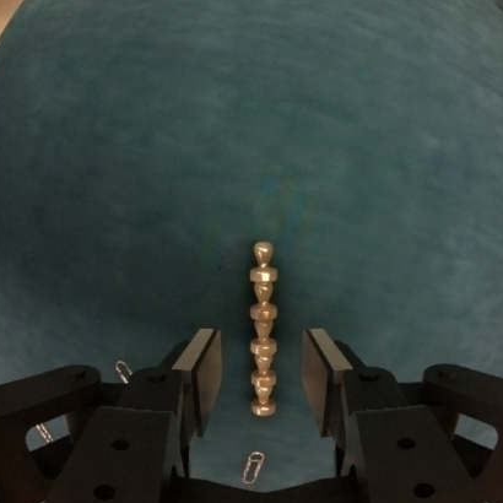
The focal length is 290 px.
How far apart are the fingertips and the beaded rod at (269,346)?
Answer:
About 0.020 m.
Horizontally speaking, is point (107,146) right of the tool tip?
Answer:
No.
In gripper-forward terms, how far away is point (236,412) from the tips?
Answer:
About 0.031 m.
Relative to the hand, does point (75,318) fall on the left or right?
Answer:
Left.
How far to the left or right of where the gripper is pointing is point (236,412)?
Answer:
Left by 0.012 m.
What is the forward (approach-axis) distance from the jaw tips to point (107,146)?
Answer:
About 0.032 m.
